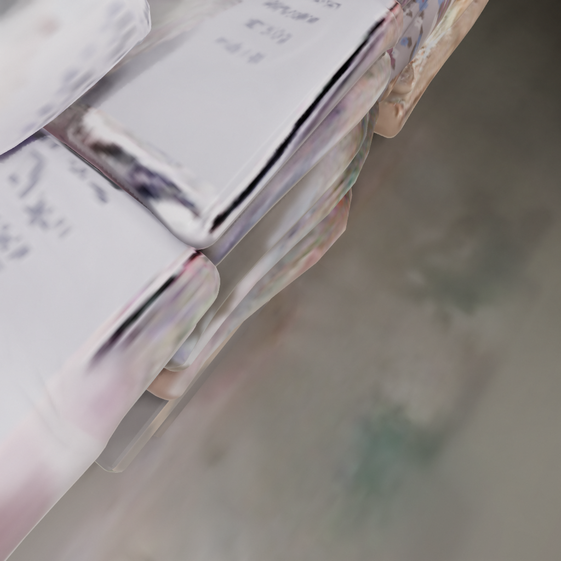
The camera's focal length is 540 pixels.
Order the spot at <55, 385> and the spot at <556, 422> by distance to the camera: which is closest? Format: JSON
Answer: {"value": "spot at <55, 385>"}
Judge whether the spot at <428, 320> lies more than 1000mm away from the camera. Format: JSON
Answer: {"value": false}
How far is the spot at <476, 150> from me, looking through this camera in mm? Format: JSON
Answer: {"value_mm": 707}
Based on this photo, what's the distance between the spot at <55, 385> and the spot at <519, 451> in mm? Format: JSON
Answer: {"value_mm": 517}
How far off is the spot at <476, 150> from the spot at <160, 206> in mm? Format: JSON
Answer: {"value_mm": 572}
is the camera less than 130mm away from the spot at <160, 206>
Format: JSON
Answer: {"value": false}
Check whether the distance from the camera to the spot at <32, 473> is below 400mm. Format: JSON
Answer: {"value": true}
